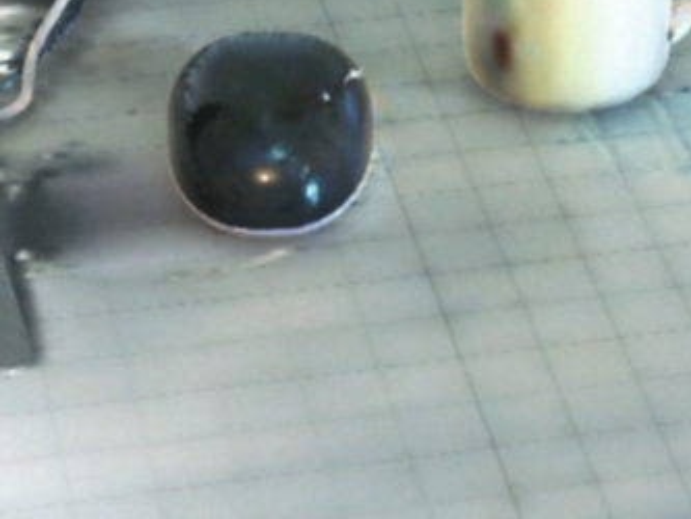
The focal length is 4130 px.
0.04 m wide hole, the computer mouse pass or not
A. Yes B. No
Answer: B
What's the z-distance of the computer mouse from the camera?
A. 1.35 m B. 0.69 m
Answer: A
